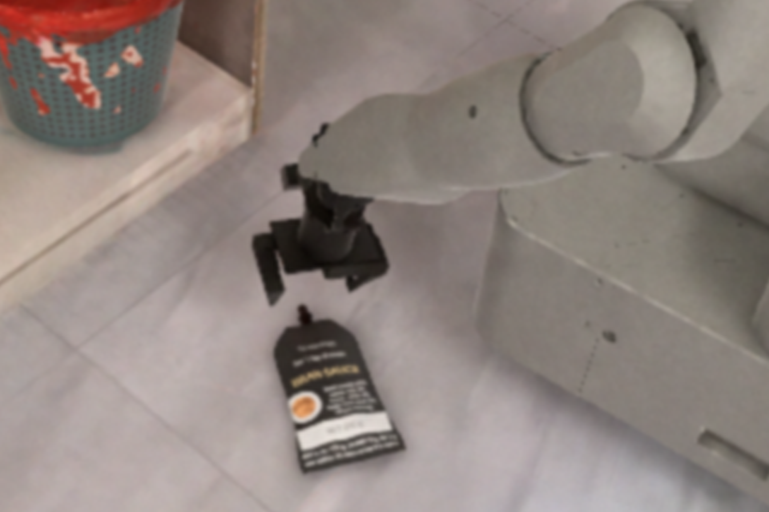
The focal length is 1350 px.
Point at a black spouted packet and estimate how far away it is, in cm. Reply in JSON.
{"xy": [316, 356], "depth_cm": 147.5}
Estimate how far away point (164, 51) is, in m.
1.525
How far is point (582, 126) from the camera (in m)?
0.977
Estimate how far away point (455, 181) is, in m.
1.143
